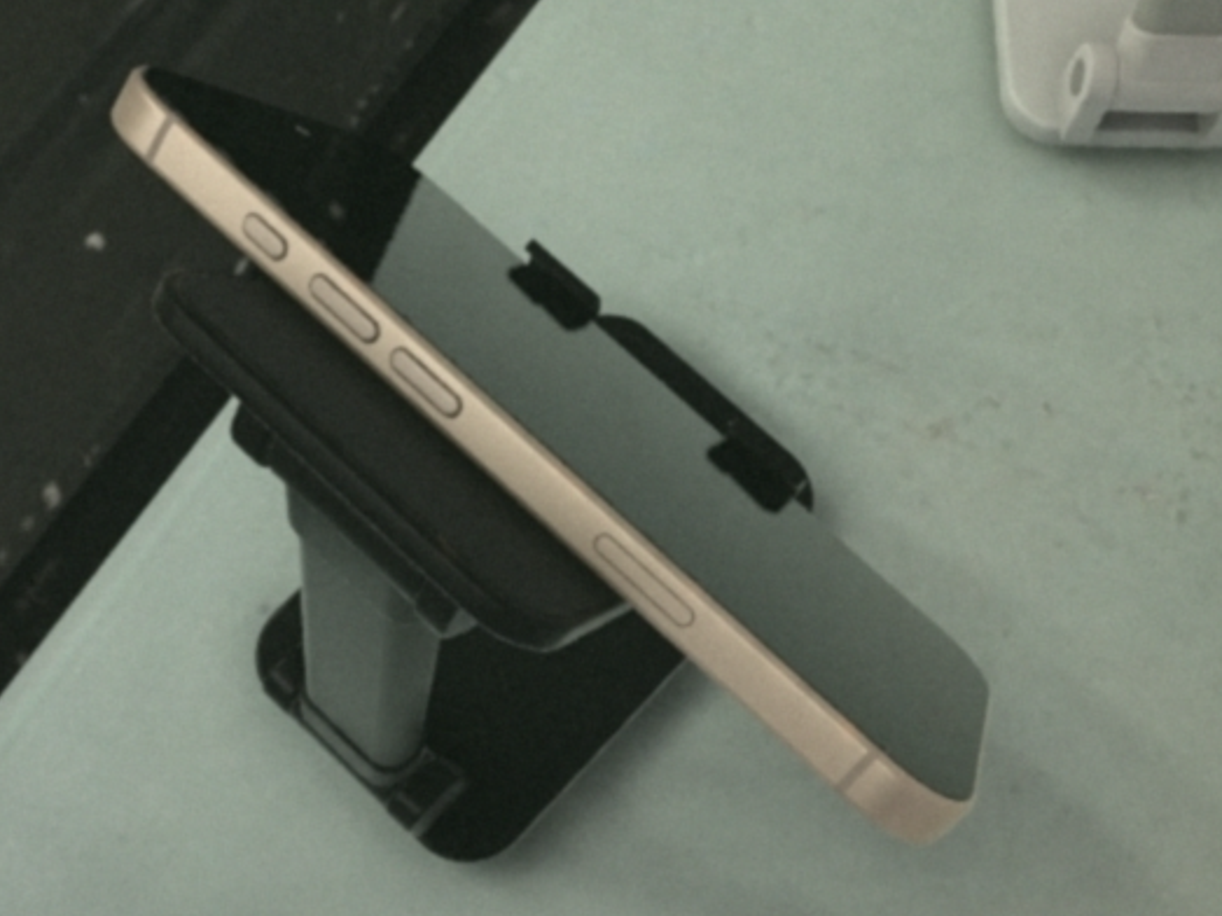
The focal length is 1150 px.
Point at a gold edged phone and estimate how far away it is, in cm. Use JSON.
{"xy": [407, 314], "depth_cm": 14.4}
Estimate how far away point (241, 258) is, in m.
0.262
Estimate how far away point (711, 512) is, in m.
0.163
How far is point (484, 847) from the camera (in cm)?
23.3
